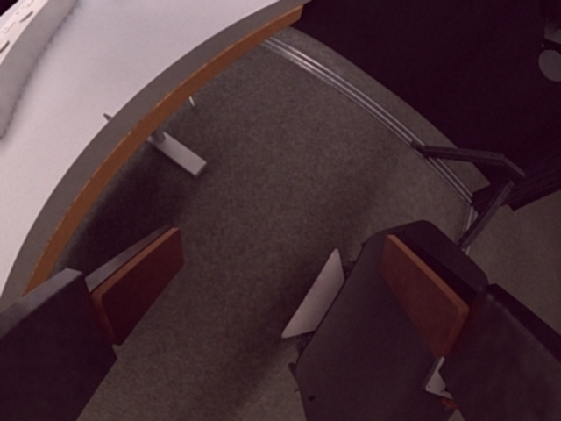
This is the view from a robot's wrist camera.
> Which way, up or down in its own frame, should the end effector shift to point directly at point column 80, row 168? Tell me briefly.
The gripper should go up.
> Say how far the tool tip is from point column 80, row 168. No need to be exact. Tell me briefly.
10 centimeters.
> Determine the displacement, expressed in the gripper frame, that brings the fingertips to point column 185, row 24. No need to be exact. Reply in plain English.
6 centimeters left, 12 centimeters up and 6 centimeters forward to reach point column 185, row 24.
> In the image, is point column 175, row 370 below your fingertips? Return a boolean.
True.
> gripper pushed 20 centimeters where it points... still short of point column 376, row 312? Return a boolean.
true
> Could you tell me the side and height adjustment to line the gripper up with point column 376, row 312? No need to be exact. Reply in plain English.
18 centimeters right and 26 centimeters down in the gripper's own frame.
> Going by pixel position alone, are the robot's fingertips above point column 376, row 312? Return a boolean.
True.
